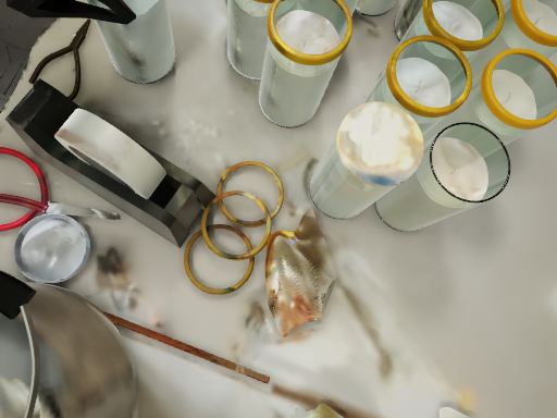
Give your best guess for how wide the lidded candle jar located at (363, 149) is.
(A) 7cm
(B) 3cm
(A)
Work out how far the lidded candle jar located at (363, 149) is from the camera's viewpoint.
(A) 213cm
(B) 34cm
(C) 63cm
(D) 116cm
(B)
